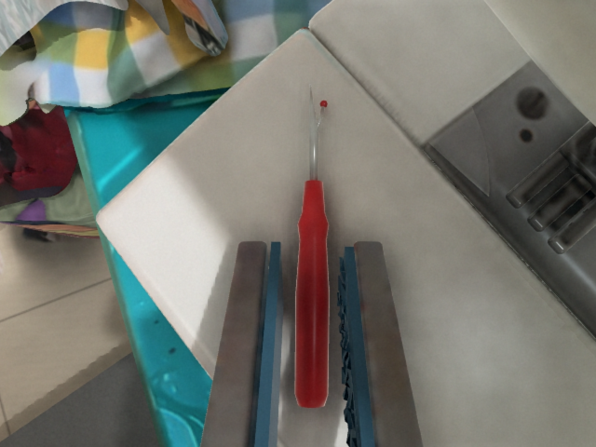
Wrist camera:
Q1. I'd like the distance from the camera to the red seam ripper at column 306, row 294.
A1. 4.5 in

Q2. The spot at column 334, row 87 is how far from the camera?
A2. 5.1 in

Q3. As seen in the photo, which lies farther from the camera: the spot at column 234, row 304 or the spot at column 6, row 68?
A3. the spot at column 6, row 68

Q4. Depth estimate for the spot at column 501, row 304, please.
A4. 4.6 in

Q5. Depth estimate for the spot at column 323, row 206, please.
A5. 4.7 in

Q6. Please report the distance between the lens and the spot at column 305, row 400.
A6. 4.3 in

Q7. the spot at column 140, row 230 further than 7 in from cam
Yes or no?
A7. no

